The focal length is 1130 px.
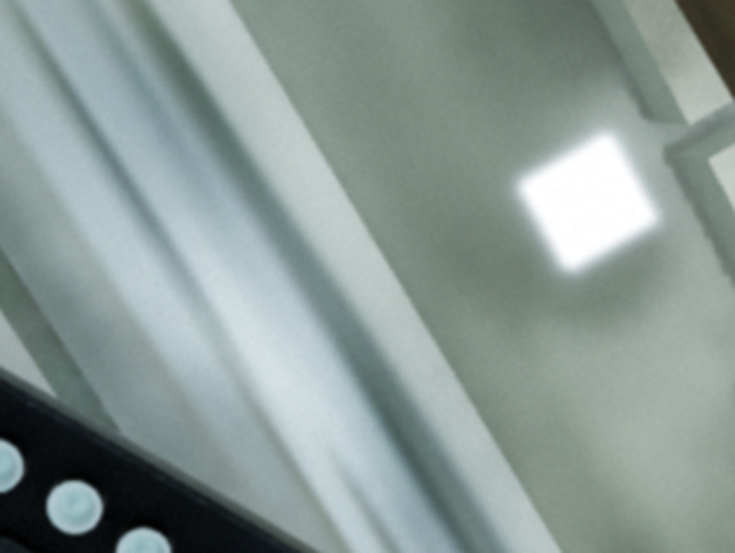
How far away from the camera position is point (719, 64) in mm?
208

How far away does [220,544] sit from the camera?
20.9cm

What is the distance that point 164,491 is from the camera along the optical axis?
0.674 feet

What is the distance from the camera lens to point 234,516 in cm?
20.3

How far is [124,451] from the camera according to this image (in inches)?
7.83

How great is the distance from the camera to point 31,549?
0.20 m

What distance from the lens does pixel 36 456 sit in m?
0.20

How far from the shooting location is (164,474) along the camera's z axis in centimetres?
20.0
